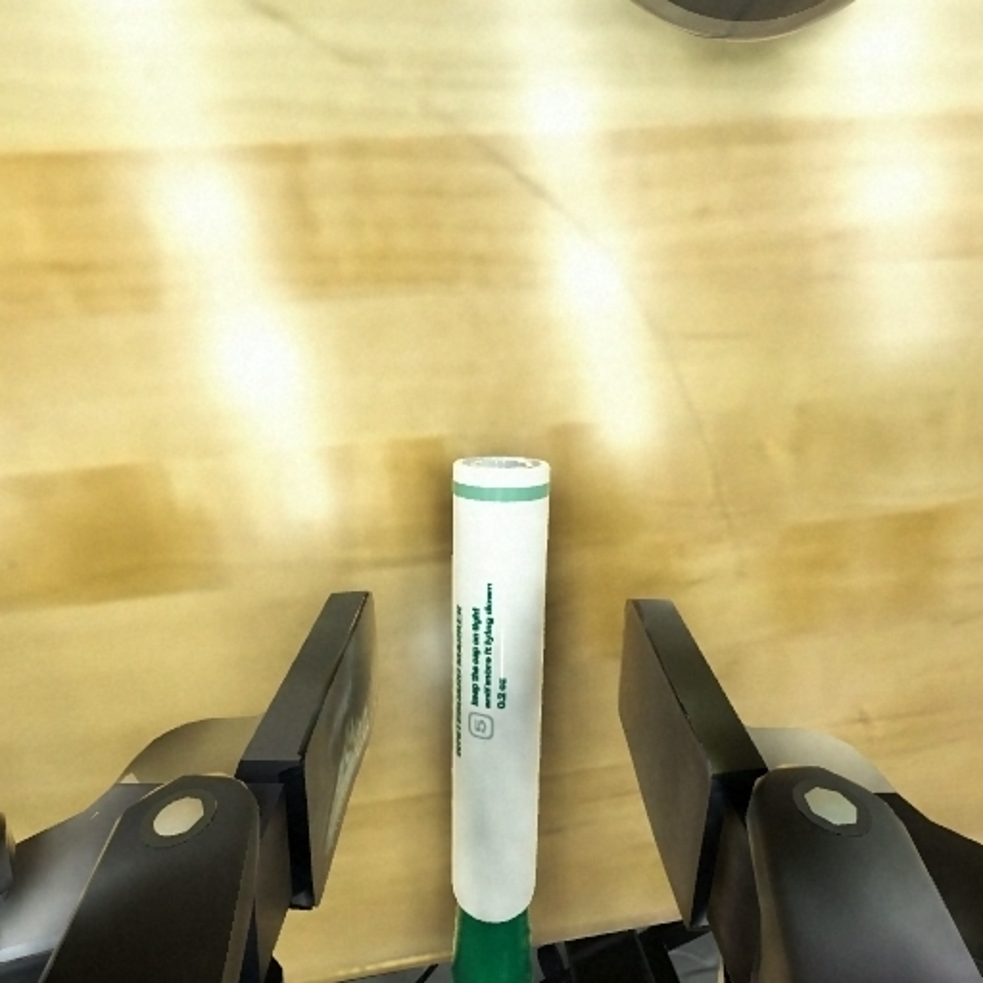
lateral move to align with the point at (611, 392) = 0.023m to the right
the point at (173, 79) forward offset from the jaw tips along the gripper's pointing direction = 0.027m
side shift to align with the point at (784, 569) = 0.063m to the right
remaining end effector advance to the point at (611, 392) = 0.031m
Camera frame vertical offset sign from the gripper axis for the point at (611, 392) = up
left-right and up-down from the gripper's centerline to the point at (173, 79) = 0.054m to the left, 0.090m up
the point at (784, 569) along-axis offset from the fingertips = 0.031m
